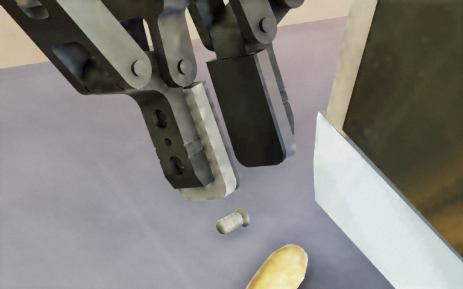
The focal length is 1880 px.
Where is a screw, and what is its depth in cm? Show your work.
Position in the image: (229, 221)
Edge pixels: (217, 229), (247, 214)
Apparent size = √((247 − 217)² + (229 − 214)²) = 34 px
Physical size ≈ 1.1 cm
Distance from the camera = focal length × physical size / apparent size = 1880 × 1.1 / 34 = 60.8 cm
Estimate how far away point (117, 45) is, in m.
0.561
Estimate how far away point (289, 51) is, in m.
0.716
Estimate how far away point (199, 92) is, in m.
0.585
